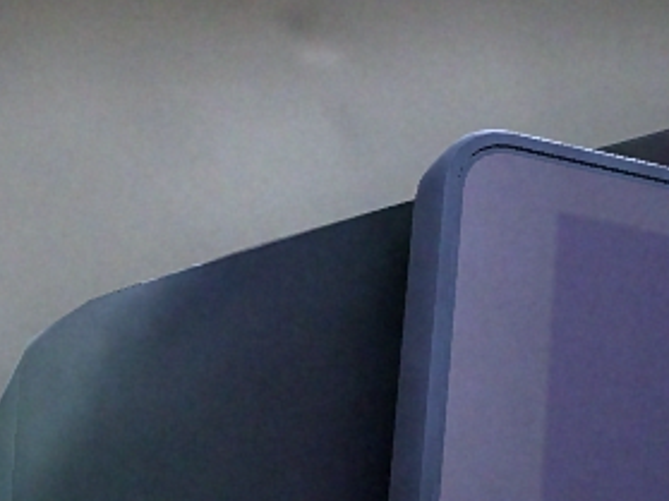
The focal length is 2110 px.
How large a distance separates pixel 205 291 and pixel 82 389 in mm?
20

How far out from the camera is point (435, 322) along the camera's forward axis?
24.2 centimetres

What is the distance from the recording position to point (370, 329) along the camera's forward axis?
10.01 inches

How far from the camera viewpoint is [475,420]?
0.788 feet

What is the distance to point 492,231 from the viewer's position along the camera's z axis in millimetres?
249

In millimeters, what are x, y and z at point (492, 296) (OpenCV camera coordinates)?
(18, 5, 246)

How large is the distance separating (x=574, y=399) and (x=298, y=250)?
37mm

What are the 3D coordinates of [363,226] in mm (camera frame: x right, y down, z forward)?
(3, -3, 259)

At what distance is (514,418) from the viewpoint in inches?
9.52

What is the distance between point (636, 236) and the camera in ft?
0.836

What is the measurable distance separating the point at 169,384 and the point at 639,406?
0.054 meters

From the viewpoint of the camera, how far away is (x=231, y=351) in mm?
247

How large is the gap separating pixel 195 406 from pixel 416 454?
0.086 ft

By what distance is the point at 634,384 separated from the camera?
248 millimetres

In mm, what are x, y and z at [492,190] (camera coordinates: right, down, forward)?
(19, -7, 250)

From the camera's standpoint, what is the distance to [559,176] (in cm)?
25.4
